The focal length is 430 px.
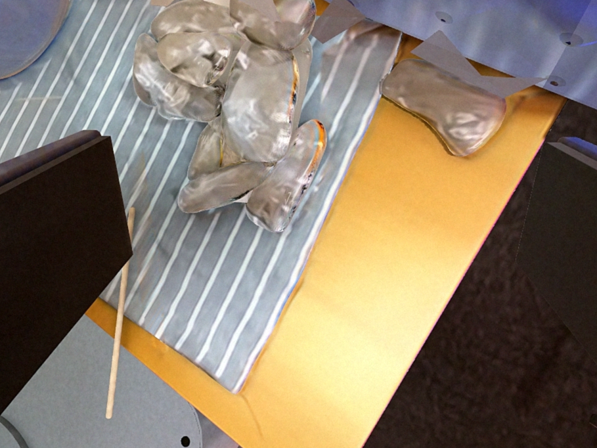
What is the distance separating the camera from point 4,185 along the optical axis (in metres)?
0.063

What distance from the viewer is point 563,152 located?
7.8cm

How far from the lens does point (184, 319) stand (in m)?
0.341

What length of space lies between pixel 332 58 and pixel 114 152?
20.6 centimetres

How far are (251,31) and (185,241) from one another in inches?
6.66

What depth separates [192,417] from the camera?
517 millimetres

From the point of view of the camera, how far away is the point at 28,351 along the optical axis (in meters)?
0.066

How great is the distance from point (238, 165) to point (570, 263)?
0.881 ft

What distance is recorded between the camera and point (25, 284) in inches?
2.57

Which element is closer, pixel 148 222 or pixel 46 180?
pixel 46 180

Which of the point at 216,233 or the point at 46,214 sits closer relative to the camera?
the point at 46,214

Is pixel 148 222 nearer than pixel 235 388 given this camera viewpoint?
No

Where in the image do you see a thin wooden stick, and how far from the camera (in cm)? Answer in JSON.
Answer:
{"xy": [125, 278], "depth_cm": 35.9}

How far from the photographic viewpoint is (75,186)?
77mm

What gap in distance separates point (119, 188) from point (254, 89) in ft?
0.773

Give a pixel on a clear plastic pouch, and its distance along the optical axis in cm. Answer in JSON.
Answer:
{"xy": [456, 83], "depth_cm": 29.2}

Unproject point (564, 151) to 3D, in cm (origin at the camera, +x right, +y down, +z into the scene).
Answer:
(5.0, -1.4, 7.8)

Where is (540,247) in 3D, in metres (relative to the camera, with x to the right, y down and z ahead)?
(0.049, 0.005, 0.086)

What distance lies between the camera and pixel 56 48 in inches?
16.55
